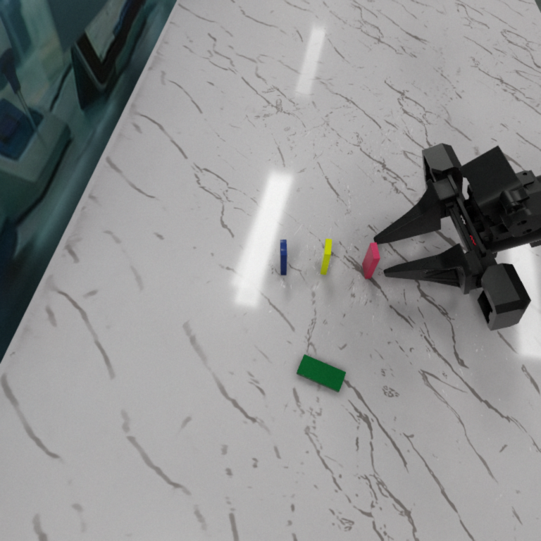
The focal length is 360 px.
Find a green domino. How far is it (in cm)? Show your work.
Pixel: (322, 370)
Opposite edges: (300, 364), (342, 382)
Size in pixels = √((342 - 300)² + (382 - 364)²) = 46 px
Physical size ≈ 4.3 cm
Depth = focal length × physical size / size in pixels = 360 × 4.3 / 46 = 33.7 cm
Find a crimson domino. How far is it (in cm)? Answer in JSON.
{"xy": [372, 261], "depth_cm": 36.4}
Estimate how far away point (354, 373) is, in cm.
34.7
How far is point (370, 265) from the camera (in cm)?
37.2
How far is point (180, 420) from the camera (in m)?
0.330
